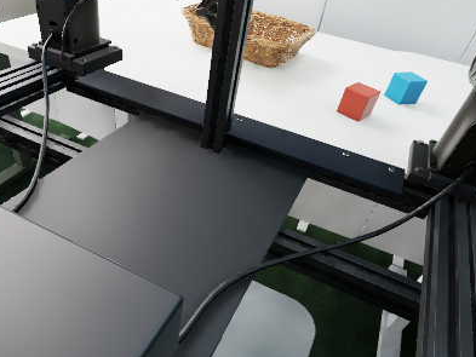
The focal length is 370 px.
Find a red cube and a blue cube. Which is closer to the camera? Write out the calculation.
Red cube: pixel (362, 105), depth ≈ 67.7 cm
Blue cube: pixel (407, 90), depth ≈ 75.3 cm
Comparison: 67.7 < 75.3
Closer to the camera: red cube
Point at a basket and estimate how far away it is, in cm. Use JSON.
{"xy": [282, 50], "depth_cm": 79.7}
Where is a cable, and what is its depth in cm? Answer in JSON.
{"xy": [287, 258], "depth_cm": 37.3}
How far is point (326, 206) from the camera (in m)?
1.524
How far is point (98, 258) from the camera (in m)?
0.265
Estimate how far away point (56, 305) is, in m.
0.234
